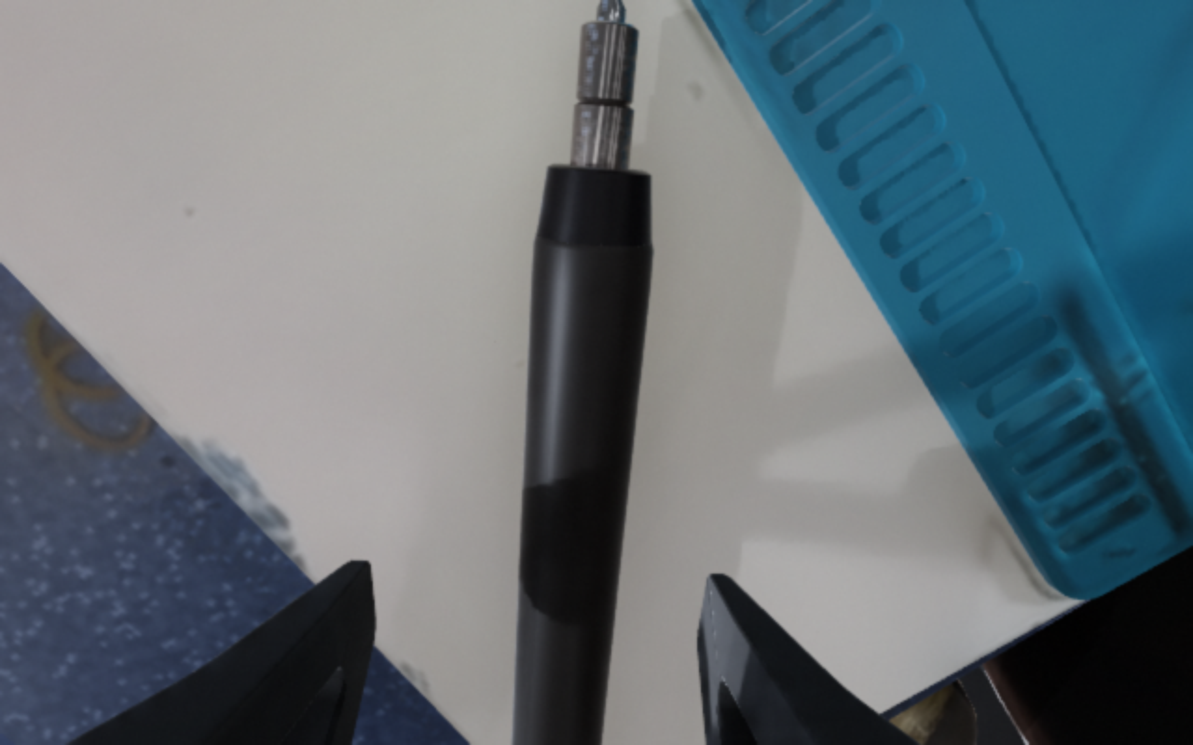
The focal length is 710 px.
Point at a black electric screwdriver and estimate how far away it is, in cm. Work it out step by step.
Position in the image: (593, 382)
Edge pixels: (527, 369), (640, 378)
Size in pixels = √((640 - 527)² + (378 - 369)²) = 113 px
Real size ≈ 1.7 cm
Depth = focal length × real size / size in pixels = 710 × 1.7 / 113 = 10.7 cm
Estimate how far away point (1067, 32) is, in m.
0.103
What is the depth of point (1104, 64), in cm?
10.4
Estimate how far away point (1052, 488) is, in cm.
12.5
